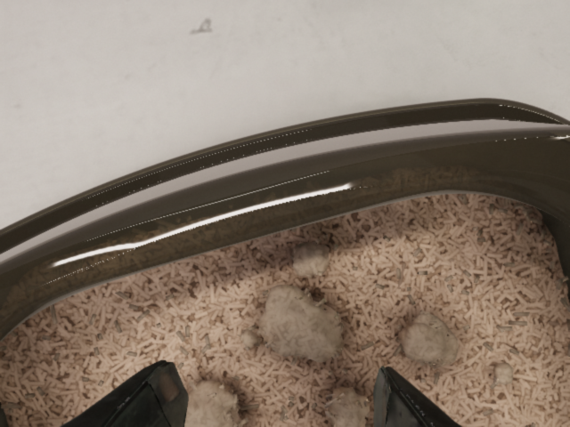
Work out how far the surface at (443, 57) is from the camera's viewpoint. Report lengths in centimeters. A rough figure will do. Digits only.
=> 24
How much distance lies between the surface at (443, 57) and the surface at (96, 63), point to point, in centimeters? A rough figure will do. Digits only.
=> 17
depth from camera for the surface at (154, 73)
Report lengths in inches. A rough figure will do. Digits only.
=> 10
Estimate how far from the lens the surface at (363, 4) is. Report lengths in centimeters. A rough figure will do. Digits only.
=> 24
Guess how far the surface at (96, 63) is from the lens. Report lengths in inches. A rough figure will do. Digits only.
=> 10
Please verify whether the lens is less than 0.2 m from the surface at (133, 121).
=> No.
